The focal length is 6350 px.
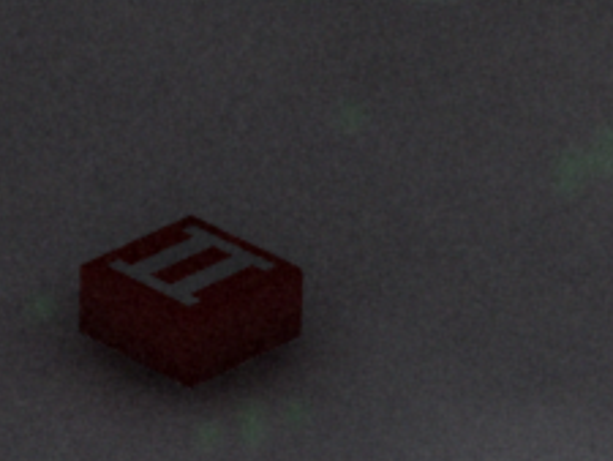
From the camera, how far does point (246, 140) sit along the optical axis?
26.08 inches

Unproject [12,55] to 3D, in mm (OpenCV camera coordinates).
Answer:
(-31, -19, 678)

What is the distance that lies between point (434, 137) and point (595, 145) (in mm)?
17

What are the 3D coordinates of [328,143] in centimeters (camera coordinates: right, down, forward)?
(0.2, -0.9, 66.2)

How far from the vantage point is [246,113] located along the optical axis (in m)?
0.668

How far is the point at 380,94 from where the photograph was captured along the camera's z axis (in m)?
0.673

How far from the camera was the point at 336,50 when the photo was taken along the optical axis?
682mm

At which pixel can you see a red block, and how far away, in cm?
(132, 304), 61.6 cm

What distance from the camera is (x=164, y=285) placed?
0.617 metres

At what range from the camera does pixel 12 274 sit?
0.635 metres

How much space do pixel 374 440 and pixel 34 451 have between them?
0.107 feet

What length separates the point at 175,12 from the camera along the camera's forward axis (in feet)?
2.259

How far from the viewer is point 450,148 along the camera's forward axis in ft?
2.173
